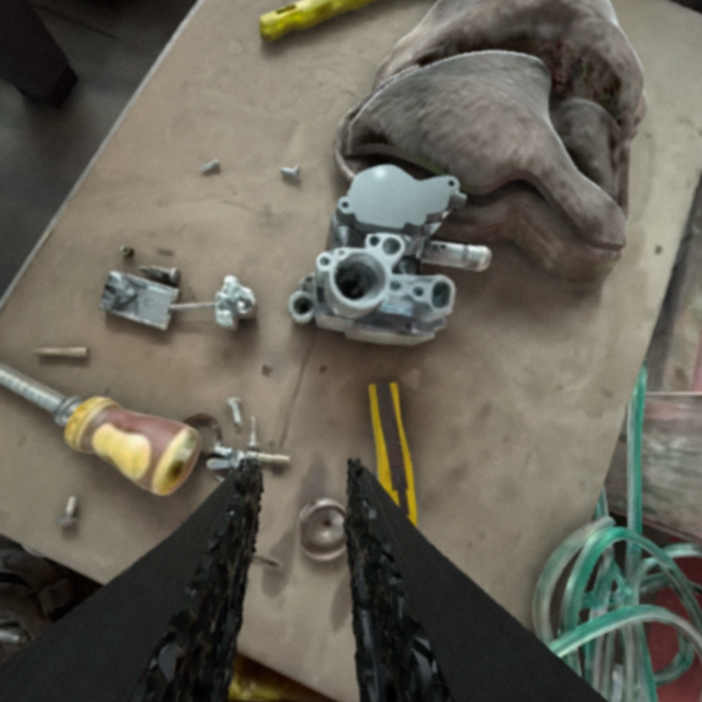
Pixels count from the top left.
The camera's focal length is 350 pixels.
> how do i move the hand so it points straight at the crumpled brown rag near (518, 108), left/right and up/down
A) left by 93 millimetres; up by 106 millimetres
B) right by 93 millimetres; up by 106 millimetres
C) right by 93 millimetres; down by 106 millimetres
D) left by 93 millimetres; down by 106 millimetres
B
> Which of the two, the spot at pixel (475, 290) or the spot at pixel (260, 376), is closer to the fingers of the gripper?
A) the spot at pixel (260, 376)
B) the spot at pixel (475, 290)
A
> Is the separation between the spot at pixel (620, 368) and the tool tip below 300 millimetres?
A) Yes
B) No
A
> Along the gripper's pointing direction, would the crumpled brown rag near (518, 108) lie beyond a 180 millimetres advance?
A) No
B) Yes
A
